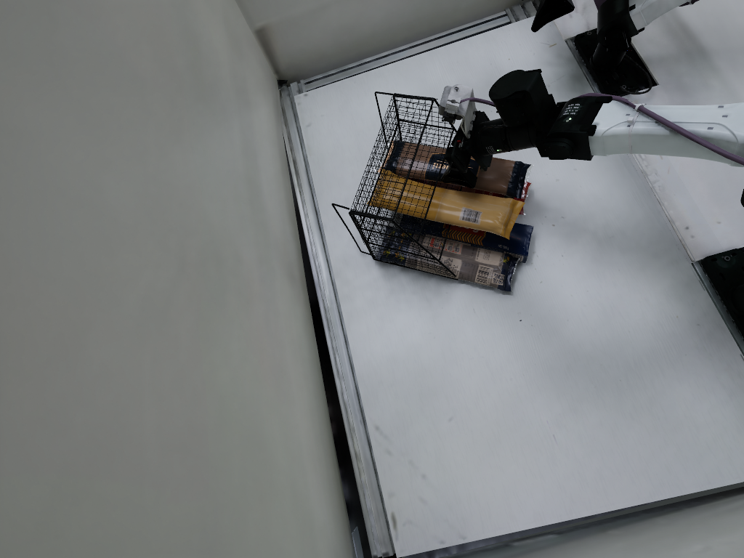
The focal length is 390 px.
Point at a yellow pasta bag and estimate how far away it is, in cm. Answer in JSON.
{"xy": [448, 211], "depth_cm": 76.6}
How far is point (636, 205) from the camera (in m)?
0.826
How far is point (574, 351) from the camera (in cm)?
76.2
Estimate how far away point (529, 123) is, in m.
0.616
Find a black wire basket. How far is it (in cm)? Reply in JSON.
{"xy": [353, 215], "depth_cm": 69.3}
